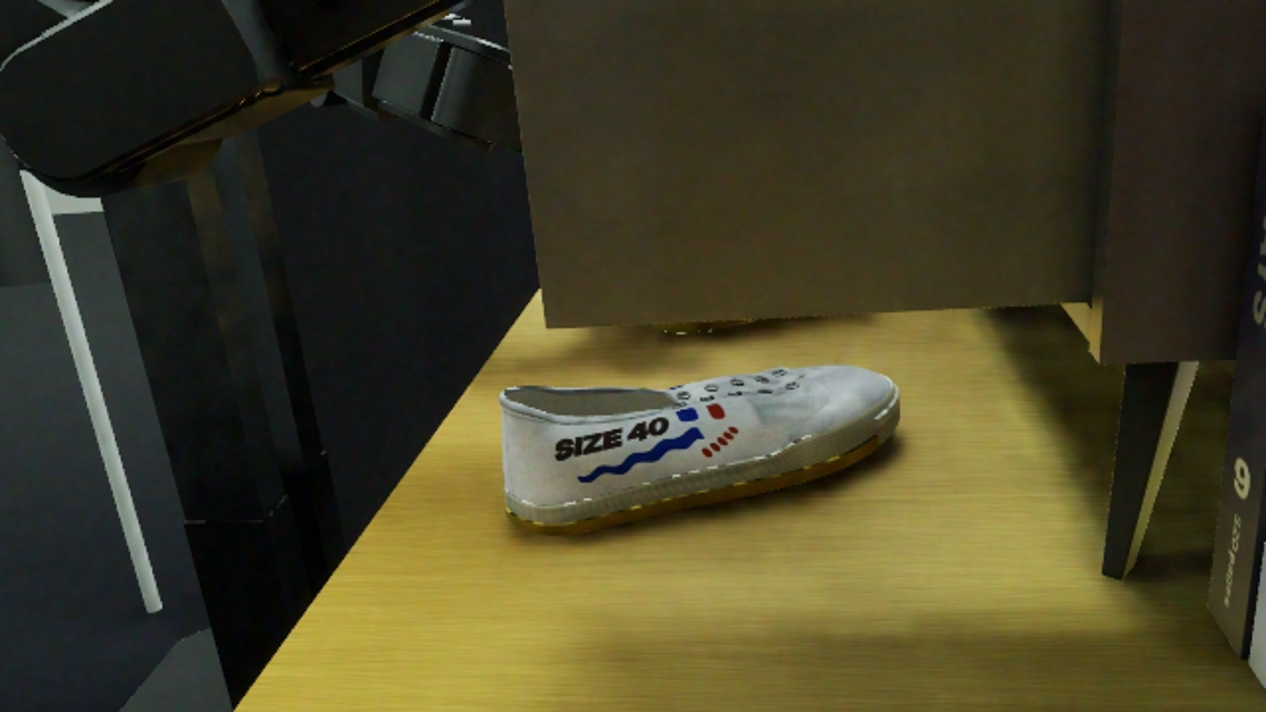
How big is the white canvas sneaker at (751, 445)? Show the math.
Real size ≈ 22.8 cm
Edge pixels: (502, 463), (889, 436)
Size in pixels = √((889 - 502)² + (463 - 436)²) = 388 px
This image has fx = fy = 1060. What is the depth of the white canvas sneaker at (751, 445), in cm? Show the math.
Depth = focal length × real size / size in pixels = 1060 × 22.8 / 388 = 62.3 cm
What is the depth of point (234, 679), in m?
1.028
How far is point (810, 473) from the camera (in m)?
0.606
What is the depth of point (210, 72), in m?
0.591
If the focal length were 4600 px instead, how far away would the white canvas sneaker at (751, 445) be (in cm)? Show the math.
Depth = focal length × real size / size in pixels = 4600 × 22.8 / 388 = 270.3 cm
